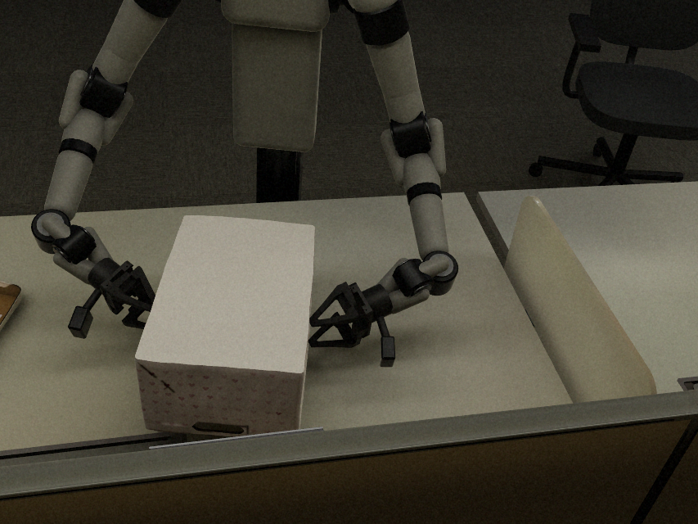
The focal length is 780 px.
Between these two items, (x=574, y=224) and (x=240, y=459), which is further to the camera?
(x=574, y=224)

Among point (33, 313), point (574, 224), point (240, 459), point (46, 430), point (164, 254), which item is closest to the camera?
point (240, 459)

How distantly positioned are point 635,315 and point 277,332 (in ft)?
2.604

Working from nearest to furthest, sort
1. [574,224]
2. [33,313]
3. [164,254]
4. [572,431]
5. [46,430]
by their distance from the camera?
[572,431]
[46,430]
[33,313]
[164,254]
[574,224]

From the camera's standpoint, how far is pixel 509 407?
1.381 metres

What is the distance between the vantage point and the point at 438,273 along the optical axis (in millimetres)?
1341

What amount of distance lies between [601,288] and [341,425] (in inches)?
26.35

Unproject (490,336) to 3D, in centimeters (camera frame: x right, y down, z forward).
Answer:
(27.3, 14.3, 151.1)

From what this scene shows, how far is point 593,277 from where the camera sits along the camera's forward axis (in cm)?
166.8

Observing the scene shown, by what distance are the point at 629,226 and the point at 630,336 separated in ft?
1.228

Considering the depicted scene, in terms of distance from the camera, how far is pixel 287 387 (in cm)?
114.6

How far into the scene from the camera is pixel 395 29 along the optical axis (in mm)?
1349

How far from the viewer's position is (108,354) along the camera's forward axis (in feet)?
4.575

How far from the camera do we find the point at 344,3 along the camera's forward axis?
141.9 centimetres

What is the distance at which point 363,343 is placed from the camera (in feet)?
4.816

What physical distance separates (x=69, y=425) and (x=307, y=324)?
1.407 ft

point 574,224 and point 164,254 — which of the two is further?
point 574,224

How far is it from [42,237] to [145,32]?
0.399m

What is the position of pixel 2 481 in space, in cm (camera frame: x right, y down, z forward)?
(-39.8, 25.2, 89.9)

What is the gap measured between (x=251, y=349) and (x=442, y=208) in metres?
0.471

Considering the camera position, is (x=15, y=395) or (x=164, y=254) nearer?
(x=15, y=395)

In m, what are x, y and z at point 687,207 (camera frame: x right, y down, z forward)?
(0.821, -0.132, 1.898)

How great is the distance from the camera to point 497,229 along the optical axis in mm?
1774
